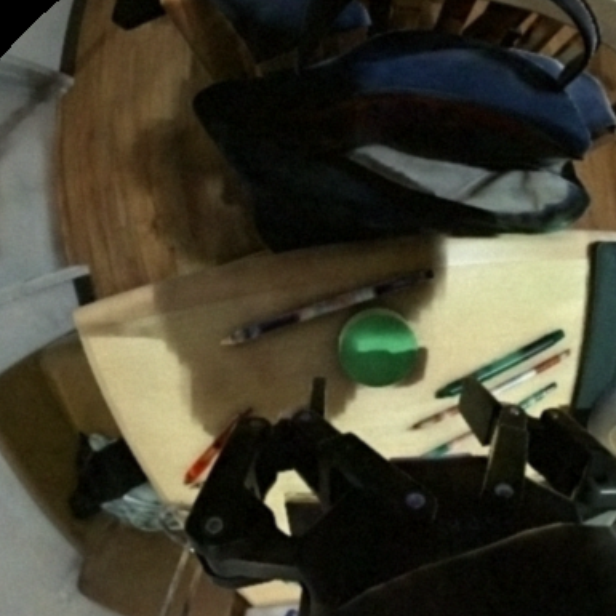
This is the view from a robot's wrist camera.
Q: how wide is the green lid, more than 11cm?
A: no
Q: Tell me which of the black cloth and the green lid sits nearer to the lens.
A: the green lid
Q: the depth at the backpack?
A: 13.0cm
